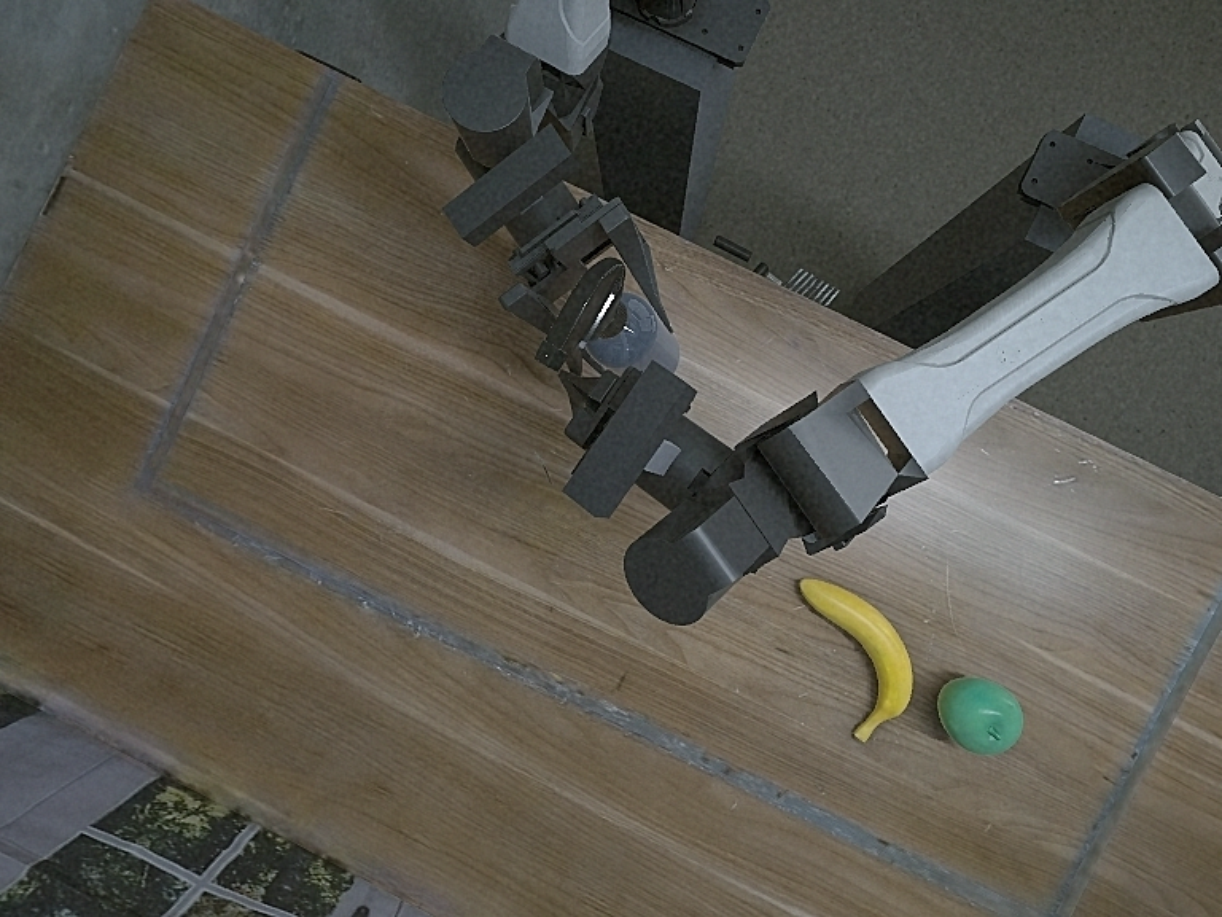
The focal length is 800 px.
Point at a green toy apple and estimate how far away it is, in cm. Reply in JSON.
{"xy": [984, 731], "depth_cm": 73.4}
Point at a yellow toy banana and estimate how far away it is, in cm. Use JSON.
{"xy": [858, 612], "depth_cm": 78.0}
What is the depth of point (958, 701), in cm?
74.6
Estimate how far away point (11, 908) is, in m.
0.621
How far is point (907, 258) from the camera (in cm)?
133.5
